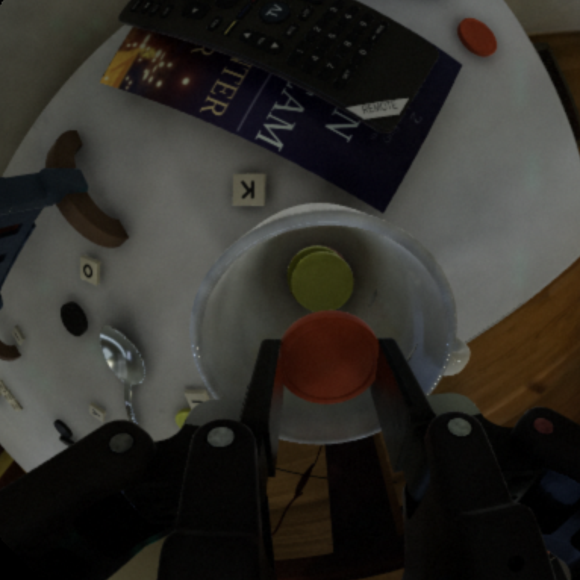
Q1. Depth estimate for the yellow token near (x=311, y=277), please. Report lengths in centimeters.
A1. 14.5 cm.

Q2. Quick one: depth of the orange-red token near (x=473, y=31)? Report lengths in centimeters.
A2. 10.2 cm.

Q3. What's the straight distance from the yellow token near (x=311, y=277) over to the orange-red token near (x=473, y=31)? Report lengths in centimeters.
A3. 20.9 cm.

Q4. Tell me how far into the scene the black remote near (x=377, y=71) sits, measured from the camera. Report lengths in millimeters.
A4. 87 mm.

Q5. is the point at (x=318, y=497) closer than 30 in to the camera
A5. No.

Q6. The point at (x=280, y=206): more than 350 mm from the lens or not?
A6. No.

